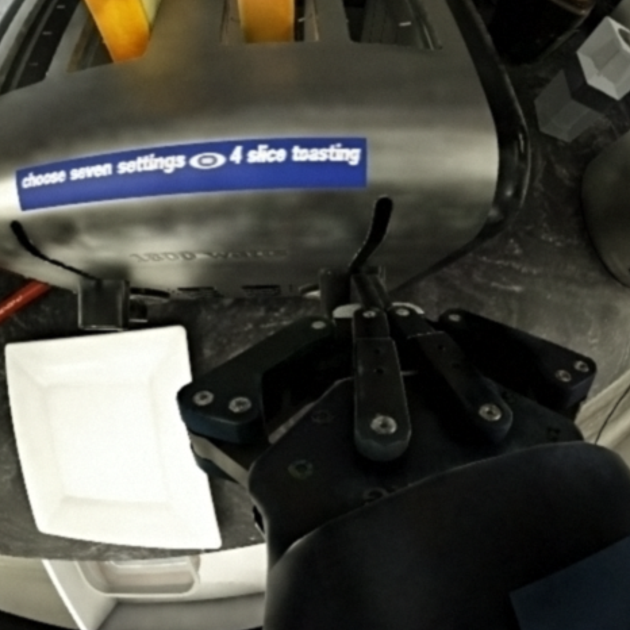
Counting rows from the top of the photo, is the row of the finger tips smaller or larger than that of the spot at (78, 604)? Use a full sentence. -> The row number is smaller for the finger tips.
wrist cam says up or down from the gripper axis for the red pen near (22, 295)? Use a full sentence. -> As shown by the wrist cam, the gripper reaches the red pen near (22, 295) in aim by moving down.
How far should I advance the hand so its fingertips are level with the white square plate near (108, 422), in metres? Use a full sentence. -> Measured along the approach axis, the fingertips are short of the white square plate by 0.034m.
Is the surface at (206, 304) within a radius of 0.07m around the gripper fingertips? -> no
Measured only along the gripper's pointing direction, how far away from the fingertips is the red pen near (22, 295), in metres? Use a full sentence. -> Measured along the approach axis, the fingertips are short of the red pen near (22, 295) by 0.086m.
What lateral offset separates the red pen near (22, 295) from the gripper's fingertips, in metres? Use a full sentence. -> Measured sideways from the fingers, the position of the red pen near (22, 295) is 0.280m to the left.
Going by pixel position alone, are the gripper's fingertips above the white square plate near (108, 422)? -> Yes.
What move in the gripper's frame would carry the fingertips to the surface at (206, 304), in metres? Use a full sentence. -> It's 0.103m to the left, 0.057m down and 0.098m forward in the gripper's frame.
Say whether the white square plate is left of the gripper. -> yes
